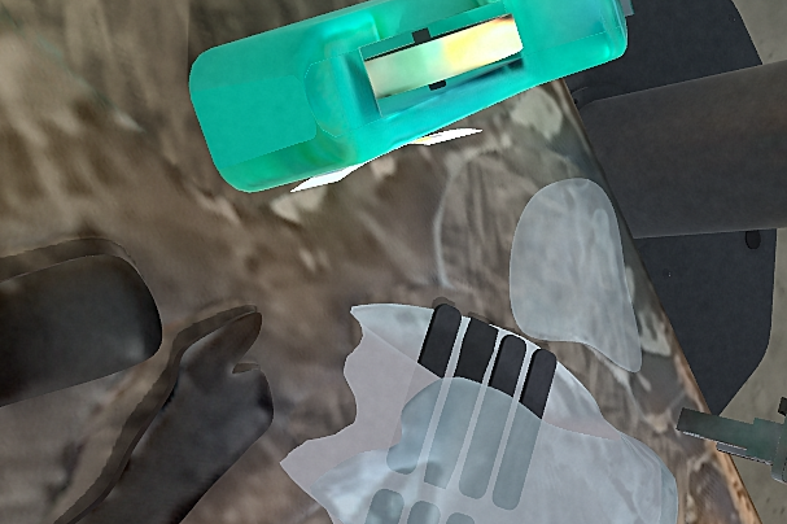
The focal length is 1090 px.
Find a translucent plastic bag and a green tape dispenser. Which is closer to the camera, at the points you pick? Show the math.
Translucent plastic bag: pixel (412, 470), depth ≈ 52.6 cm
Green tape dispenser: pixel (332, 112), depth ≈ 42.8 cm
Compare the depths: 42.8 < 52.6
Closer: green tape dispenser
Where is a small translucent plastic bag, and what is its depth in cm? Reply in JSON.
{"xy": [567, 241], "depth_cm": 61.8}
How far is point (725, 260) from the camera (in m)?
1.343
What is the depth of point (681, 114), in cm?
105.3
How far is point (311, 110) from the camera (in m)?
0.427
